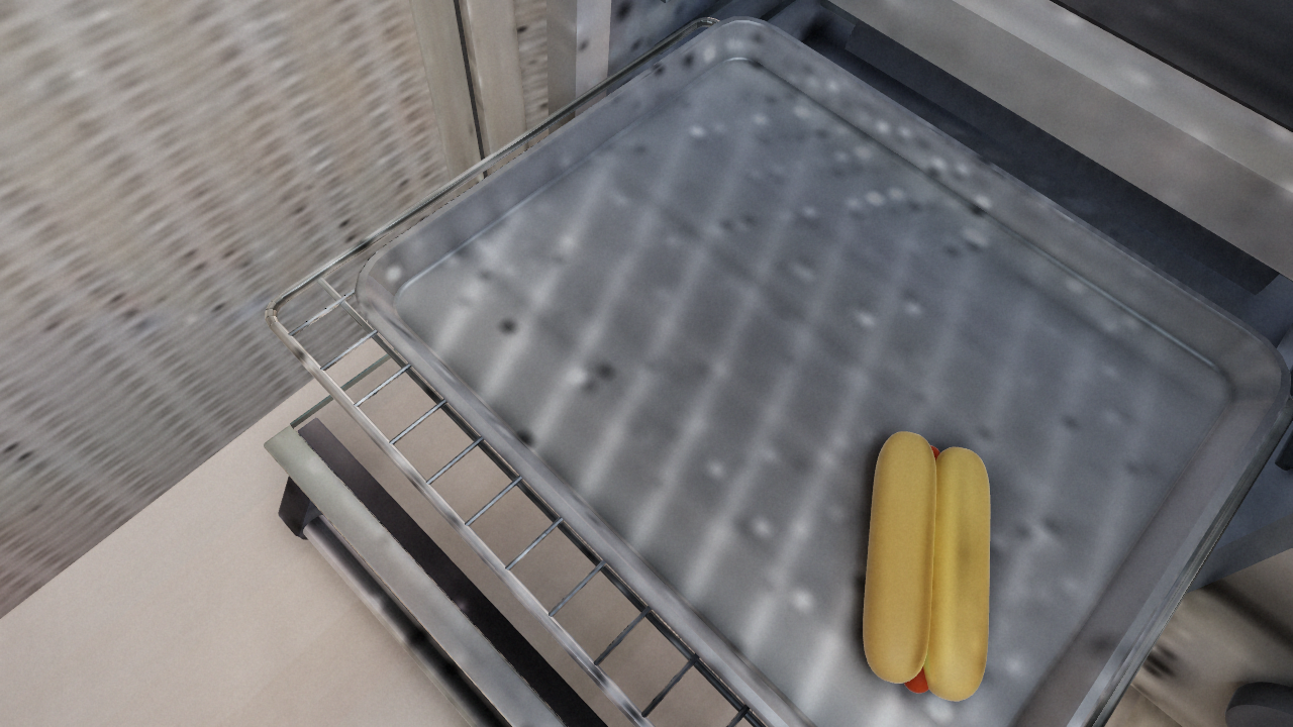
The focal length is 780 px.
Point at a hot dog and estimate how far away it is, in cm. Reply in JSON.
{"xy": [933, 598], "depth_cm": 21.4}
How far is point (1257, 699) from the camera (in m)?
0.254
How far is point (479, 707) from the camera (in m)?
0.293
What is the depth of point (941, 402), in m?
0.261
